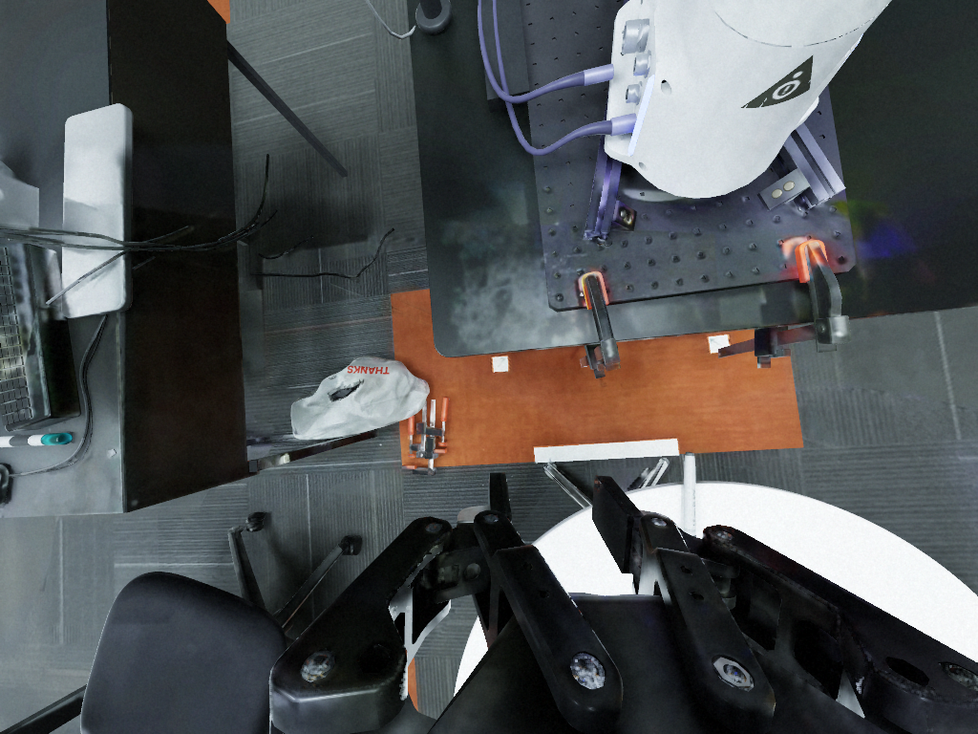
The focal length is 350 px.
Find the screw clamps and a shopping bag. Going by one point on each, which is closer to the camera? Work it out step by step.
Screw clamps: at (429, 450), depth ≈ 112.7 cm
Shopping bag: at (378, 401), depth ≈ 102.4 cm
Depths: 102.4 < 112.7
Answer: shopping bag
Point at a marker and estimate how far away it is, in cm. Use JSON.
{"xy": [25, 441], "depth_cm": 50.5}
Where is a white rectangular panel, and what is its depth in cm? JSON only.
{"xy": [93, 160], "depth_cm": 52.1}
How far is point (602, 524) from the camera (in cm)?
14.8
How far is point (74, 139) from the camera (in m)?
0.530
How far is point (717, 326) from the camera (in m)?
0.382
